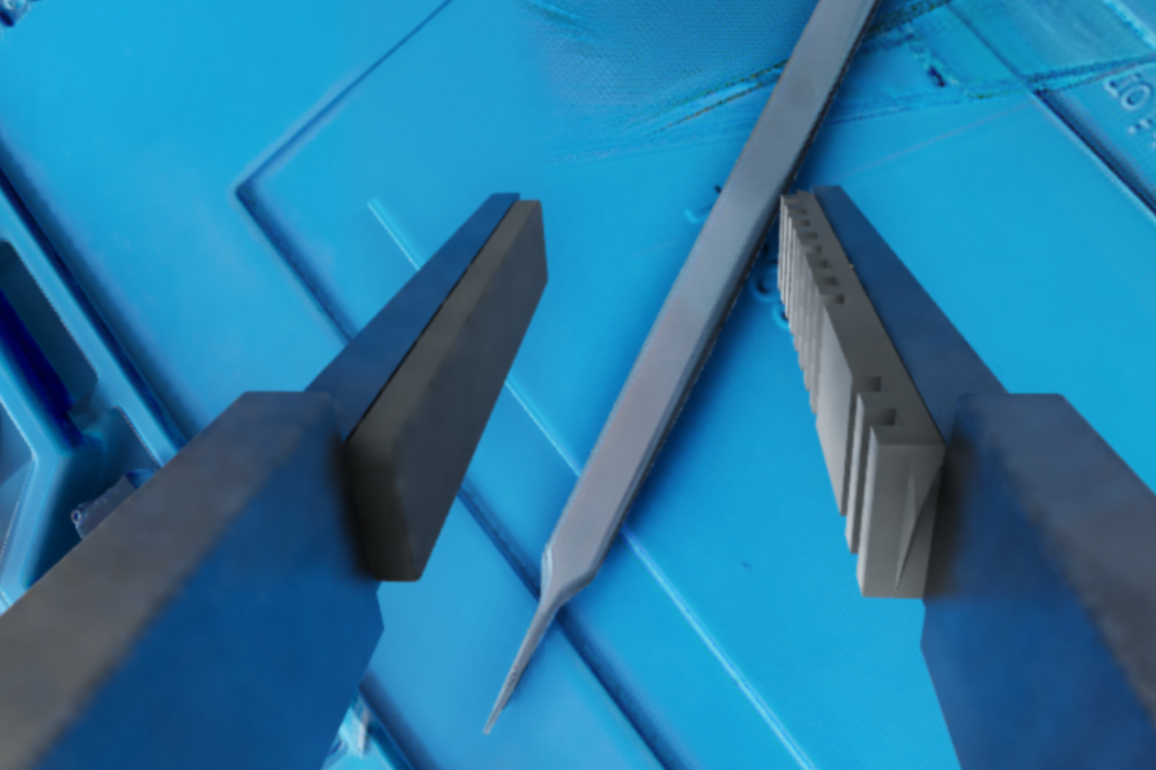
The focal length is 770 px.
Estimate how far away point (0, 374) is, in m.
0.141
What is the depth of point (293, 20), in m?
0.147
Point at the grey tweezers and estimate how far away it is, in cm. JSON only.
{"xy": [582, 530], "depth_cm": 12.2}
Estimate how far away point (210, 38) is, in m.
0.149
